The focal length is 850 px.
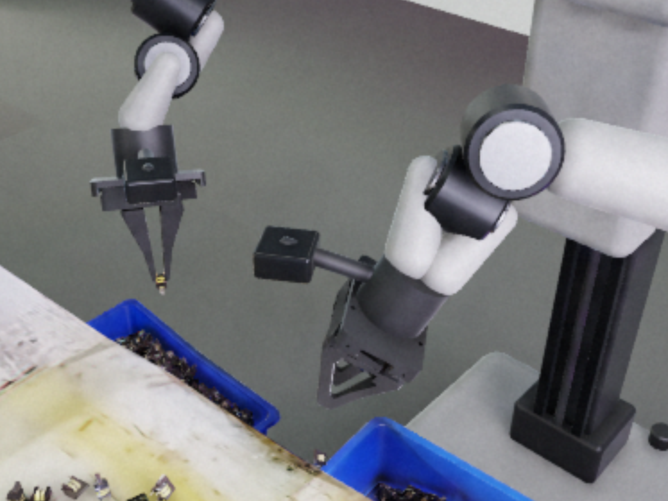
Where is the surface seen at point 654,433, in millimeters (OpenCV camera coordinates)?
(525, 301, 1359)

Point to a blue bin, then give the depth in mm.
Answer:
(113,324), 1285 mm

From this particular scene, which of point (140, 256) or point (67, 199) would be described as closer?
point (140, 256)

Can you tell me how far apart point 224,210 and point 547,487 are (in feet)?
4.30

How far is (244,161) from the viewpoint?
8.424ft

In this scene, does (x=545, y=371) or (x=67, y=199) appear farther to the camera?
(x=67, y=199)

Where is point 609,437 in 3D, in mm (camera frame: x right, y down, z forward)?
(426, 289, 1284)

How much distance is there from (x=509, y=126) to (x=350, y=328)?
177 millimetres

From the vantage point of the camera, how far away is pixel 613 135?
538 millimetres

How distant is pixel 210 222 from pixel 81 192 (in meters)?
0.41

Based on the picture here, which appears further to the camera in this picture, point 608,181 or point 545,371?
point 545,371

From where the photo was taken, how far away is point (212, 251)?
2.19 m

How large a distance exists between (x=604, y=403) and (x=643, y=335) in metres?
0.70

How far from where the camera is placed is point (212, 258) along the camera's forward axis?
7.099 feet

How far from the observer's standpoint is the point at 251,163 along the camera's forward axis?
255.9 cm

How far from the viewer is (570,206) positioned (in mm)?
963

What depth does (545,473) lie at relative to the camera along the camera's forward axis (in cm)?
133.1

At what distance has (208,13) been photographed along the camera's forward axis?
78.3 centimetres
